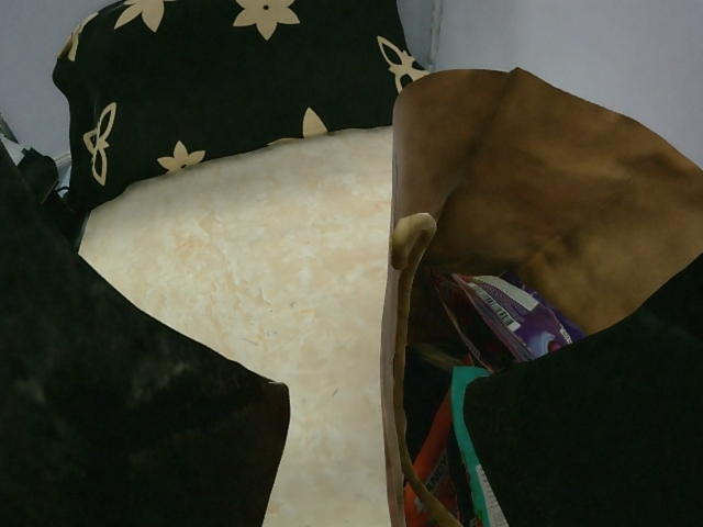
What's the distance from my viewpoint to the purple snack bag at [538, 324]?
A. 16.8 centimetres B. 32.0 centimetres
A.
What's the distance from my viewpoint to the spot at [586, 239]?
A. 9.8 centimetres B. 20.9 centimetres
B.
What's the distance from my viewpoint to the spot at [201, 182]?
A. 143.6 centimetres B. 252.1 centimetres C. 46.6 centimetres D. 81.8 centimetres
C.
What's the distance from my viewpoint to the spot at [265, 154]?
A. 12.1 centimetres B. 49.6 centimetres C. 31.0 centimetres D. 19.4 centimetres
B.
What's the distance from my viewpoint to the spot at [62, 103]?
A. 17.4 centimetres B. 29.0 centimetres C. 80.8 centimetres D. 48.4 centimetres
D.
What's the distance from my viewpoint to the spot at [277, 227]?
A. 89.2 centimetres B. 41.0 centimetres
B.
